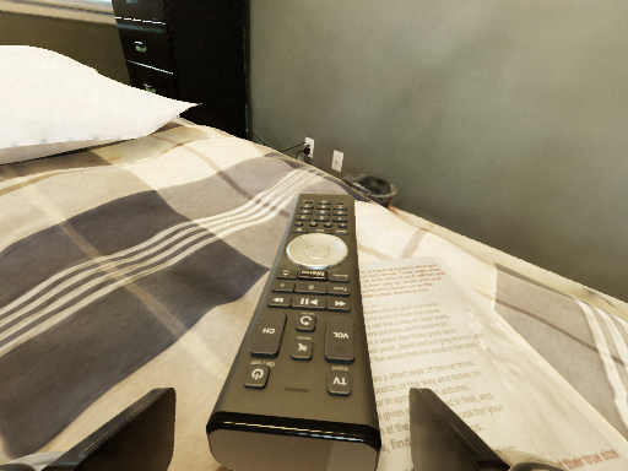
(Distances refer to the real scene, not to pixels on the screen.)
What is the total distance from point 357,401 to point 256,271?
0.466 ft

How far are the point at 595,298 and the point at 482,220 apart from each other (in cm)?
51.7

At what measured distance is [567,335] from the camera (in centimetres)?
17.9

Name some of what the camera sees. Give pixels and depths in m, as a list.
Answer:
- black remote control [297,325]: 0.107 m
- white pillow [43,93]: 0.306 m

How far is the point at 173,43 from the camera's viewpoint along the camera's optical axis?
136.1cm

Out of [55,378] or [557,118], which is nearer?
[55,378]

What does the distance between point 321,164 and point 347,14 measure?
0.760m

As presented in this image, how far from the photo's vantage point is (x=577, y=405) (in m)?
0.104

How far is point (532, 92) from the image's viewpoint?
40.11 inches

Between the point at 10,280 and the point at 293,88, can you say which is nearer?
the point at 10,280

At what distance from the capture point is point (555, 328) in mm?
182

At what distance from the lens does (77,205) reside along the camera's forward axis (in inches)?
9.56

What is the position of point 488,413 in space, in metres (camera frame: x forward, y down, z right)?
(0.101, 0.065, 0.064)

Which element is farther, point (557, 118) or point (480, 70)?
point (480, 70)

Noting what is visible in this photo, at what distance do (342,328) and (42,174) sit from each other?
1.075 ft

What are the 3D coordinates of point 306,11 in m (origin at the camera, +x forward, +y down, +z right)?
(1.447, -1.168, -0.042)

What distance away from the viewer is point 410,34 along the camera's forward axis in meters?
1.191

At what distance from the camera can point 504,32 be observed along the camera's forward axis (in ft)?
3.291
